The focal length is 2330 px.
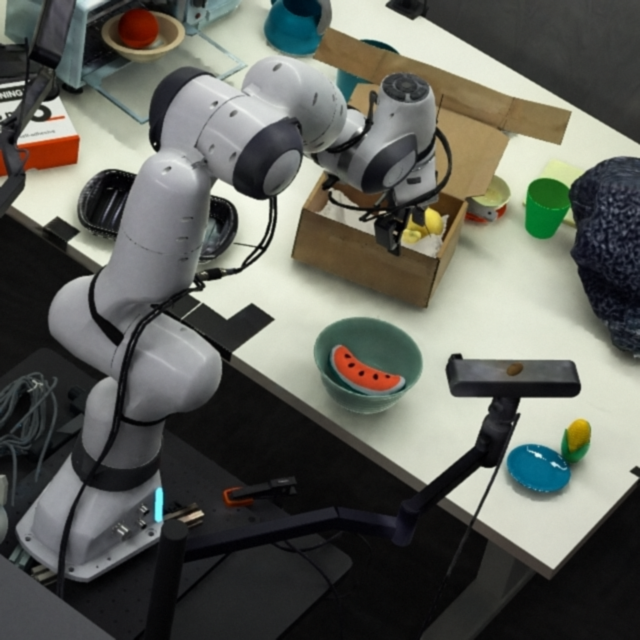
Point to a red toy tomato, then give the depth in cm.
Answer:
(134, 28), 396.2 cm

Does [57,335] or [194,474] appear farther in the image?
[194,474]

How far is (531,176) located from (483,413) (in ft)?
1.884

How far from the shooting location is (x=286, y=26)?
4.105 m

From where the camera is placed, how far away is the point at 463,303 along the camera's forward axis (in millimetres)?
3760

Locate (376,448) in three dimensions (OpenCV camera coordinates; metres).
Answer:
(0.085, 0.194, 3.513)

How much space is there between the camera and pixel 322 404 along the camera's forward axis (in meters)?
3.560

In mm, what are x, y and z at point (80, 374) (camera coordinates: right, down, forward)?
(-369, 84, 3593)

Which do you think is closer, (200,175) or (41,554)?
(200,175)

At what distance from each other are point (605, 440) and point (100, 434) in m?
0.842

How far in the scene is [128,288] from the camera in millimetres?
3023

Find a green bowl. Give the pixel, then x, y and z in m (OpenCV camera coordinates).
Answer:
[404, 361], at (0.129, 0.064, 3.571)

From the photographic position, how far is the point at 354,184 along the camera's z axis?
3.333m

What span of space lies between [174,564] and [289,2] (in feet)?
4.994

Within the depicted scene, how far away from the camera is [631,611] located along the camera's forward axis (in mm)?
4364

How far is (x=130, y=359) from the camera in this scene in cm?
306.8

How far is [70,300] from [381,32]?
4.239 ft

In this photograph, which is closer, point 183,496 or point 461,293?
point 183,496

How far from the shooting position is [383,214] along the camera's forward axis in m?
3.390

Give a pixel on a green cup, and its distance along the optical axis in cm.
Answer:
[546,204], 391.1 cm
